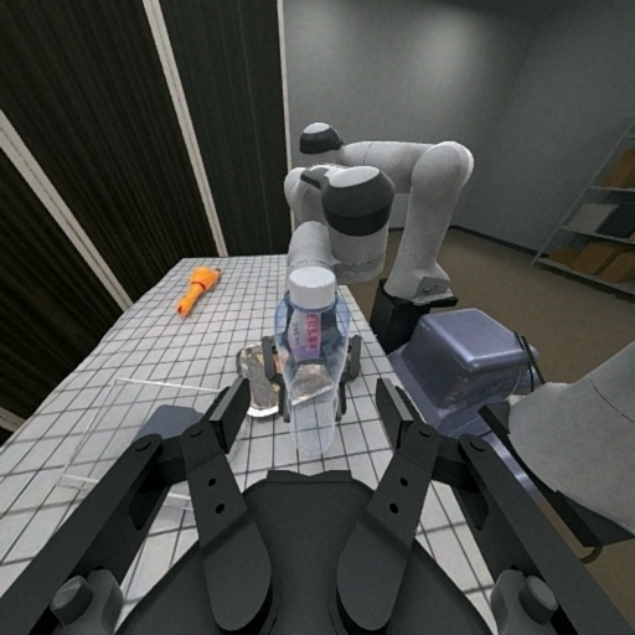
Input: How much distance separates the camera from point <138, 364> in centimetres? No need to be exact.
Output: 45 cm
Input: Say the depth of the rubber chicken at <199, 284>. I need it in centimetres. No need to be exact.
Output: 66 cm
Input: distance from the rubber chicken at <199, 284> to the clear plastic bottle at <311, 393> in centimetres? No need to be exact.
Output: 66 cm
